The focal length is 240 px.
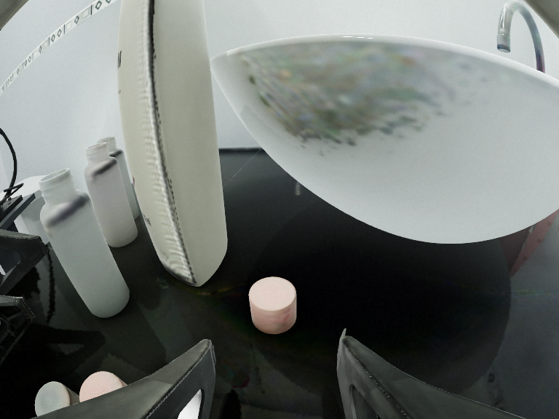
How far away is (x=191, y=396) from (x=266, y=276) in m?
0.105

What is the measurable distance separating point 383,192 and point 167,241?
4.70 inches

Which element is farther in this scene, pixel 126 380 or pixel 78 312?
pixel 78 312

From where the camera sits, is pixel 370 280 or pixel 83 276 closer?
pixel 83 276

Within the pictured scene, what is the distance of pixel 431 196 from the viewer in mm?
94

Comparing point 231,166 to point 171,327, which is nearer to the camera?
point 171,327

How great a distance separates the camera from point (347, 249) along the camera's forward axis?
0.175 m

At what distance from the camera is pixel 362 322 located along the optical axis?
0.379 ft

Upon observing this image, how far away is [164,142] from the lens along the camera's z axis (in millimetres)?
101

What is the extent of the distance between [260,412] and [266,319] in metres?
0.045

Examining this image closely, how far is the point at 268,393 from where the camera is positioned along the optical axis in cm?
8.3

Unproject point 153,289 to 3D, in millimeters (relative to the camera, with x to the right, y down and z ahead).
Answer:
(-83, 53, 139)

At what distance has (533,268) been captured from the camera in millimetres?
123

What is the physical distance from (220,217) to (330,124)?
0.307ft

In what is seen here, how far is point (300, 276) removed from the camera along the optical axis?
151 mm

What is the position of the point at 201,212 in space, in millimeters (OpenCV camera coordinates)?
(-44, 2, 131)

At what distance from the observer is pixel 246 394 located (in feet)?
0.271
